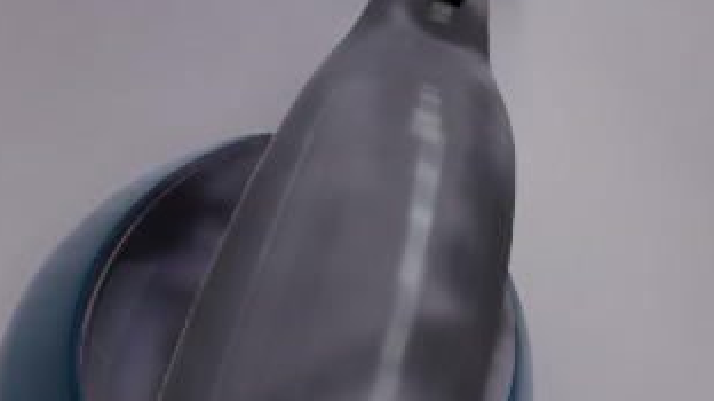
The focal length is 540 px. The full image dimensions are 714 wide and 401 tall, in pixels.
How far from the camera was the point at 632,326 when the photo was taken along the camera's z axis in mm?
187

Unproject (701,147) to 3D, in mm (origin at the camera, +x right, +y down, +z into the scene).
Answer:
(166, -25, 237)

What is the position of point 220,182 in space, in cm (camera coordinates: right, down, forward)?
(-2.4, -0.4, 10.2)

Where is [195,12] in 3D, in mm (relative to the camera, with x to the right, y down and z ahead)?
(-63, -77, 219)

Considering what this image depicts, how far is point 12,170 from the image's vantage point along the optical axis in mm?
176

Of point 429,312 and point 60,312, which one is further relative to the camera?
point 60,312

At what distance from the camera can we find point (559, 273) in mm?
192

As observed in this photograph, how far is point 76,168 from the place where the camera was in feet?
0.591

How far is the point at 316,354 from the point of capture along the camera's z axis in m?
0.041

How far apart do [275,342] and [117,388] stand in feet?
0.176

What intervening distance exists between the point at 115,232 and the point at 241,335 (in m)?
0.064

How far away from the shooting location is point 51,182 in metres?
0.177

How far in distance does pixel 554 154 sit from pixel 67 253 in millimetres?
178

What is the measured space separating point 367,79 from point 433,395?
0.090 feet

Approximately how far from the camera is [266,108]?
20.3 centimetres

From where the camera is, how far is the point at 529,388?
114 millimetres

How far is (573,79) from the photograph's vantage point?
0.243 metres

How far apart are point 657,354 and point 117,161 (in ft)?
0.633

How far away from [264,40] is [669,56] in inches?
8.39
